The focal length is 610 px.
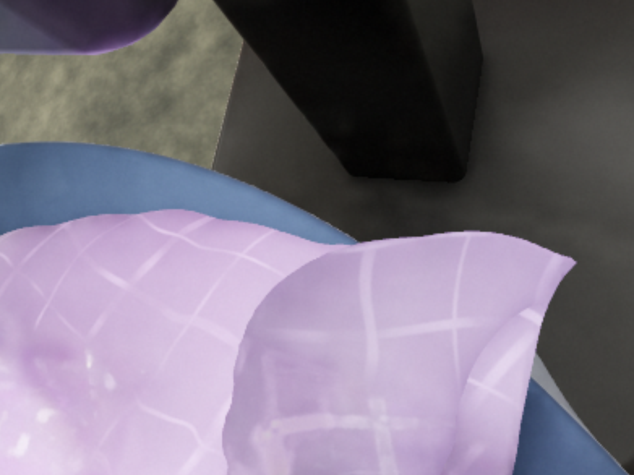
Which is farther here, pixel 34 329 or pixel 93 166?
pixel 93 166

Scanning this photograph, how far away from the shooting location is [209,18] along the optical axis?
4.533 ft

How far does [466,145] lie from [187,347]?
1.714 ft

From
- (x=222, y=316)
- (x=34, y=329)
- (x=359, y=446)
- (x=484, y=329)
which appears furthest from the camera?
(x=34, y=329)

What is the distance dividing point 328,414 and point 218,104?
1.157 m

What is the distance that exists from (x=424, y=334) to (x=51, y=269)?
0.748ft

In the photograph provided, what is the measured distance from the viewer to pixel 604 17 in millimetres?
758

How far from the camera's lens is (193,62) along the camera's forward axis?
1361 millimetres

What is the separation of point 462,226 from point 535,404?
19.11 inches

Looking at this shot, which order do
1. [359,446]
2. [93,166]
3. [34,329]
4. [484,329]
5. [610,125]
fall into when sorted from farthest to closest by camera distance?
[610,125] > [93,166] > [34,329] > [484,329] > [359,446]

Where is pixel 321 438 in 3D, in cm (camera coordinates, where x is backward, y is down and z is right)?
(-22.2, 7.1, 0.1)

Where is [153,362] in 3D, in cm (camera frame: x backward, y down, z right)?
(-30.6, 6.4, -8.4)

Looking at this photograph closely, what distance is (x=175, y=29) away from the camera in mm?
1409

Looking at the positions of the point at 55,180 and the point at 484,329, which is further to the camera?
the point at 55,180

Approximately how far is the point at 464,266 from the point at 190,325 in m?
0.141

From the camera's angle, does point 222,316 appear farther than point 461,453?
Yes

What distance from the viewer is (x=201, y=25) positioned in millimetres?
1385

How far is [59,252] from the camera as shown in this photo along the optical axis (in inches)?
14.10

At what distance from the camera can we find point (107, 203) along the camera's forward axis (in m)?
0.377

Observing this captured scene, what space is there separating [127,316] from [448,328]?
0.555 feet

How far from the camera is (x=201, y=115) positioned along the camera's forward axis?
51.60 inches

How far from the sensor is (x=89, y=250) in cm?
34.9

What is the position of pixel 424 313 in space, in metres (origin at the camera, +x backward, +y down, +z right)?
(-0.242, 0.029, 0.040)
